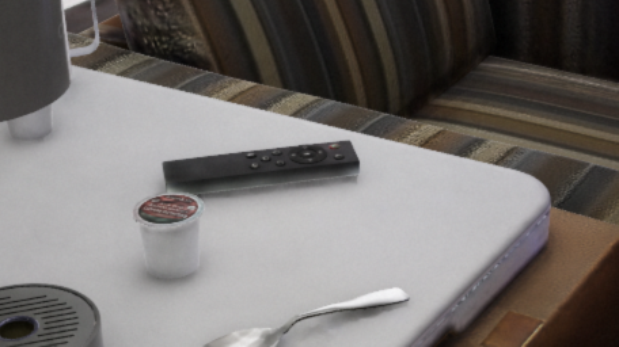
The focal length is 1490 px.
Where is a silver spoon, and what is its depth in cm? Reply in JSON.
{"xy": [235, 340], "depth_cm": 94.7}
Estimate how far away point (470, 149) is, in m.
1.307
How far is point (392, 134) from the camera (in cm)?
134.0
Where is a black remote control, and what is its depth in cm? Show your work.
Location: (257, 163)
Edges: (164, 179), (356, 156)
Size in the image = √((356 - 164)² + (179 - 156)²) = 193 px
True size ≈ 14.9 cm
Depth = focal length × true size / size in the image = 1490 × 14.9 / 193 = 115.0 cm
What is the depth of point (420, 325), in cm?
95.9
